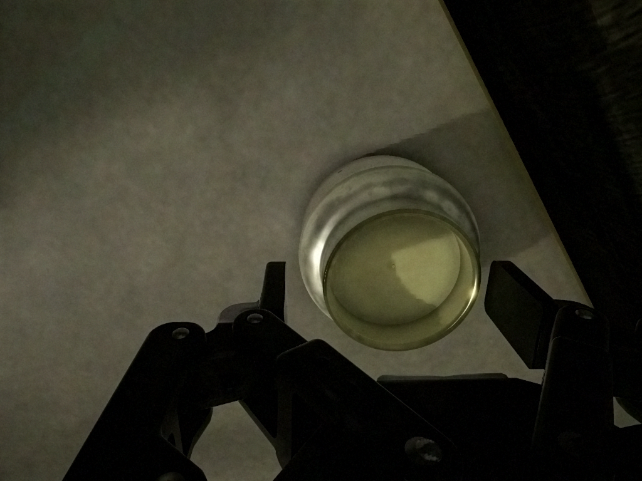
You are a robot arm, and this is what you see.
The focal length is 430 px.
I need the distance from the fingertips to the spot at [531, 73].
240 mm
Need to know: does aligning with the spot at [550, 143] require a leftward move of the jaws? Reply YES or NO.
NO
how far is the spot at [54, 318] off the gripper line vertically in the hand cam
52 mm down
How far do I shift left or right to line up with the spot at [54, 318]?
169 mm to the left
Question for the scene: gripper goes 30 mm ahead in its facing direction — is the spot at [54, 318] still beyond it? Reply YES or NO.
YES
